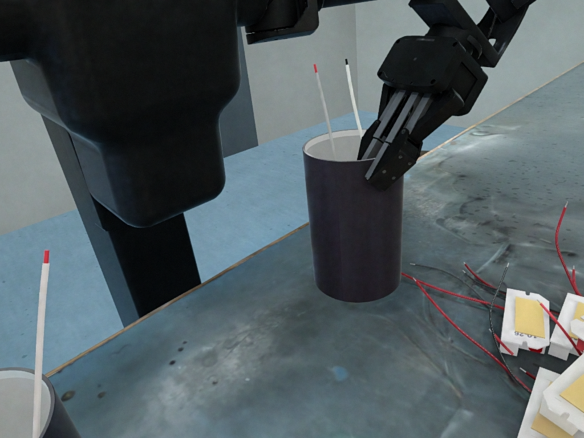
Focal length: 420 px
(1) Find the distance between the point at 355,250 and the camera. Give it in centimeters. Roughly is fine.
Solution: 44 centimetres.
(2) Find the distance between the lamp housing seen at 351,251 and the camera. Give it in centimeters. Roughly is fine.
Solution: 44 centimetres.
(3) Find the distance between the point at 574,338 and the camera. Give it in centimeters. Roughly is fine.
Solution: 42 centimetres.
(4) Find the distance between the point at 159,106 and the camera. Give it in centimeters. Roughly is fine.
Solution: 52 centimetres.
